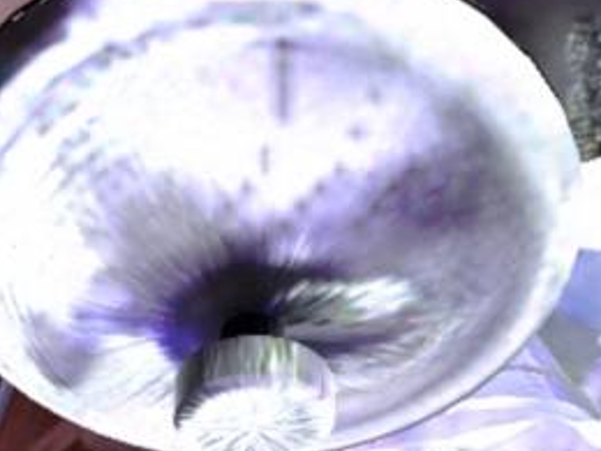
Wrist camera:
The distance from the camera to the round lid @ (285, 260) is 13.3 centimetres.
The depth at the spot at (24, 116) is 11.7 centimetres.
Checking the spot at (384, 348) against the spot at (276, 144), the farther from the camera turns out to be the spot at (384, 348).
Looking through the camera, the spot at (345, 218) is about 12.8 centimetres away.
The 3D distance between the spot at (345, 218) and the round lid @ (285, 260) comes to 1.8 centimetres.
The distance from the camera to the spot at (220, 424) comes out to 12.1 centimetres.
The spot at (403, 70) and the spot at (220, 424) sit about 8.9 centimetres from each other.
